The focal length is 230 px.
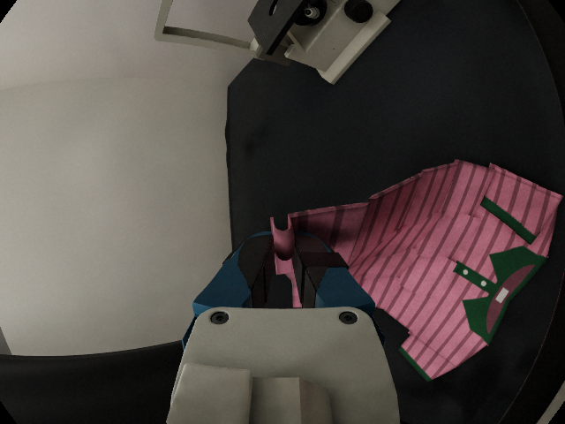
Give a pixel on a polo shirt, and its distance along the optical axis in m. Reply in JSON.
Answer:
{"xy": [472, 226], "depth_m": 0.253}

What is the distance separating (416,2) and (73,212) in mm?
1172

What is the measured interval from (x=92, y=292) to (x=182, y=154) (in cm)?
68.5

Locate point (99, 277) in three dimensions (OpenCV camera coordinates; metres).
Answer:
(-0.713, 0.256, 0.690)

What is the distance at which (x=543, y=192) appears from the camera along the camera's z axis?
164 mm

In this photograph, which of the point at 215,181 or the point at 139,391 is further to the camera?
the point at 215,181

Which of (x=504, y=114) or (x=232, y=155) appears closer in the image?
(x=504, y=114)

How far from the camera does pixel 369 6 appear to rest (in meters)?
0.28

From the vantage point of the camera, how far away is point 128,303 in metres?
0.75

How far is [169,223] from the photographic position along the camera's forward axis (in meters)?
0.87

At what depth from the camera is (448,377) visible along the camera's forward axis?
10.69 inches

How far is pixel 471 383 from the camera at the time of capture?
231 millimetres

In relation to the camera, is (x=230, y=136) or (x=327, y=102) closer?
(x=327, y=102)

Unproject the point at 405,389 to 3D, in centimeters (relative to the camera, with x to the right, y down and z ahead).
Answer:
(25.9, 37.4, 34.3)

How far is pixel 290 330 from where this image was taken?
0.07 m

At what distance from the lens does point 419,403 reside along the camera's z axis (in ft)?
1.01

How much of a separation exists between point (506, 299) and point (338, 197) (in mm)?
383

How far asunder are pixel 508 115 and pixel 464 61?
0.11 m
